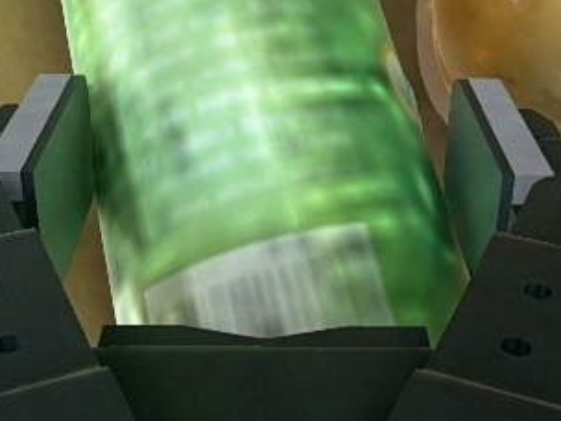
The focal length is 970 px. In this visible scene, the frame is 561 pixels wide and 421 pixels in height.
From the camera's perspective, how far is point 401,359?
3.47 inches

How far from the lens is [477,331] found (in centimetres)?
8.2

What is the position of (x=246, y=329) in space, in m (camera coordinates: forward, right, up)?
(0.130, -0.005, -0.016)

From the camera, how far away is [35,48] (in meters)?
0.192

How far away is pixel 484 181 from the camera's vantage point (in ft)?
0.429

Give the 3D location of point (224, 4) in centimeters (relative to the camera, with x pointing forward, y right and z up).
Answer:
(14.8, -0.9, 3.1)

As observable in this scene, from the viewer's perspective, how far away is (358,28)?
0.155m

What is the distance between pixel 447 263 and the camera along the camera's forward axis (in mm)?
143

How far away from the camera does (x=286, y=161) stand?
0.138 meters

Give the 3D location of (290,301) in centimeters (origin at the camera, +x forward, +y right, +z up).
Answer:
(13.0, 0.1, -1.2)

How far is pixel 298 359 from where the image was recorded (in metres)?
0.088

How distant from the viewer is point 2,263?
0.297 ft
